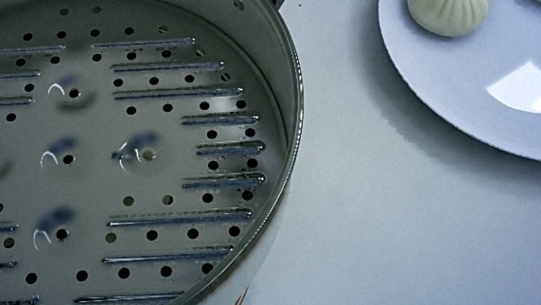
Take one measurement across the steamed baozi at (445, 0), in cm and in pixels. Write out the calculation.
Actual span ≈ 7.6 cm
Endpoints: (407, 0), (489, 0)
Span in the image = 489 - 407 = 82 px
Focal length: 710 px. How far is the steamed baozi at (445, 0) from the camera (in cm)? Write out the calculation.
Depth = focal length · actual span / span in the image = 710 · 7.6 / 82 = 65.8 cm
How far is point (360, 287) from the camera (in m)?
0.569
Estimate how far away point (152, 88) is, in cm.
48.3
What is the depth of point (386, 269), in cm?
57.7
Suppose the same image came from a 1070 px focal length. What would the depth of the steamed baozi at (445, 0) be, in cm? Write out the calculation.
Depth = focal length · actual span / span in the image = 1070 · 7.6 / 82 = 99.2 cm
